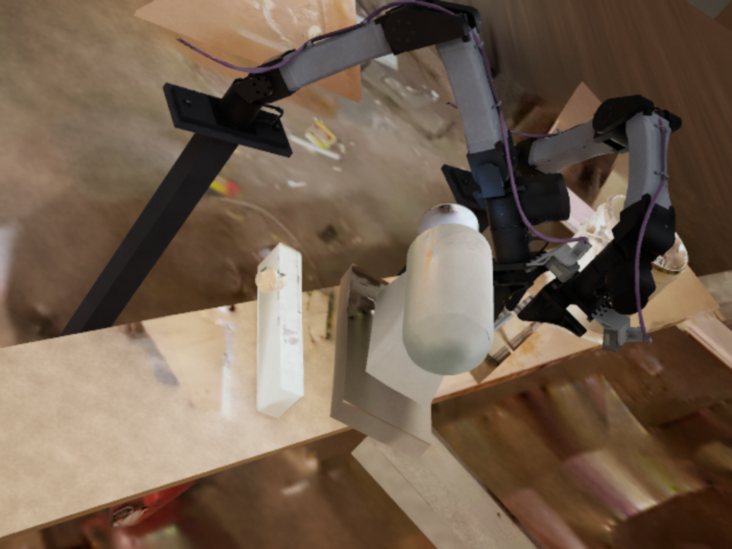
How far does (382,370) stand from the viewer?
1661mm

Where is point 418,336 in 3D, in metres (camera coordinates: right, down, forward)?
(0.069, 0.083, 1.564)

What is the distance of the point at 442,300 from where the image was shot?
5.119 feet

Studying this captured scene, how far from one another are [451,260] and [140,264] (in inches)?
29.91

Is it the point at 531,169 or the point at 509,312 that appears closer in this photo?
the point at 509,312

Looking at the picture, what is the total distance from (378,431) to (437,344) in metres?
0.171

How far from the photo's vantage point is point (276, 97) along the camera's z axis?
189.1 cm

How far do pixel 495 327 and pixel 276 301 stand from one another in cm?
43.3

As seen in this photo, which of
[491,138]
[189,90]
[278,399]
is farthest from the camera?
[189,90]

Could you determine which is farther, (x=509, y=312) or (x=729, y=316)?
(x=729, y=316)

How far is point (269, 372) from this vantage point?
5.114 feet

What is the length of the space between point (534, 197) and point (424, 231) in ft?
0.742

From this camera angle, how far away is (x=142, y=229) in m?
2.120

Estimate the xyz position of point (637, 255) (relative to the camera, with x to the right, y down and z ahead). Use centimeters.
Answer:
(41.4, -2.9, 179.4)

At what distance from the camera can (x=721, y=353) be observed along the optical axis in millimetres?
2521

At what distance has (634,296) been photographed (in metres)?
1.844

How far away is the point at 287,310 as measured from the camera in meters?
1.626
